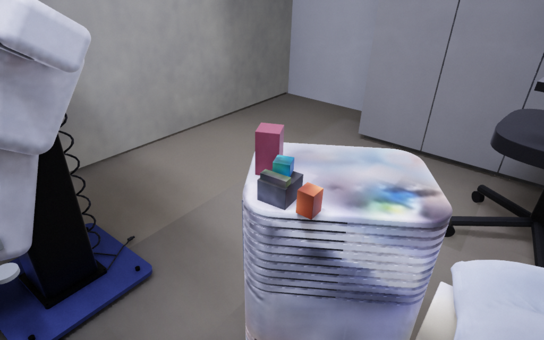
- the spot at (127, 323) depth estimate (m): 1.06
- range to the spot at (436, 279) (m): 1.24
- camera-to-spot at (125, 50) distance (m): 1.84
- distance the spot at (343, 278) to the spot at (127, 323) (m): 0.76
- the spot at (59, 262)-the spot at (343, 278) closer to camera: spot at (343, 278)
